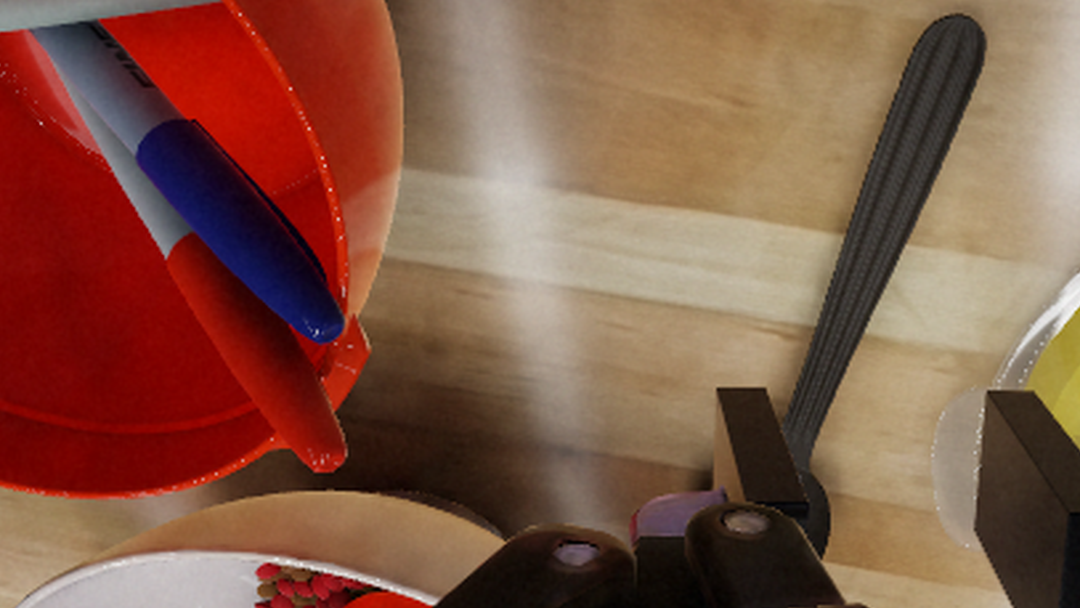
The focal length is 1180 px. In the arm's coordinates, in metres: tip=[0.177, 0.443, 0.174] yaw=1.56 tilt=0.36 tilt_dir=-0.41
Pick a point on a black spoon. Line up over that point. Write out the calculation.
Black spoon: pixel (938, 112)
Going straight down, the gripper lands at: (860, 135)
Gap right in the image ≈ 0.015 m
Gap up in the image ≈ 0.007 m
Image right, in the arm's axes = (cos(yaw), sin(yaw)) = (cos(1.56), sin(1.56)) = (0.011, 1.000)
Image up, in the arm's axes = (-sin(yaw), cos(yaw)) = (-1.000, 0.011)
Move = gap right · image right + gap up · image up = 0.015 · (0.011, 1.000) + 0.007 · (-1.000, 0.011) = (-0.007, 0.015) m
New position = tip + move = (0.177, 0.443) + (-0.007, 0.015) = (0.170, 0.458) m
Length of the move = √((-0.007)² + 0.015²) = 0.017 m
Already lined up (within 0.02 m)? 0.017 < 0.02, so yes
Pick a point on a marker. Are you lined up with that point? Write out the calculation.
Marker: pixel (115, 102)
Going straight down, the gripper lands at: (860, 135)
Gap right in the image ≈ -0.133 m
Gap up in the image ≈ 0.025 m
Image right, in the arm's axes = (cos(yaw), sin(yaw)) = (cos(1.56), sin(1.56)) = (0.011, 1.000)
Image up, in the arm's axes = (-sin(yaw), cos(yaw)) = (-1.000, 0.011)
Move = gap right · image right + gap up · image up = -0.133 · (0.011, 1.000) + 0.025 · (-1.000, 0.011) = (-0.026, -0.133) m
New position = tip + move = (0.177, 0.443) + (-0.026, -0.133) = (0.151, 0.310) m
Length of the move = √((-0.026)² + (-0.133)²) = 0.136 m
Lined up (within 0.02 m)? 0.136 ≥ 0.02, so no
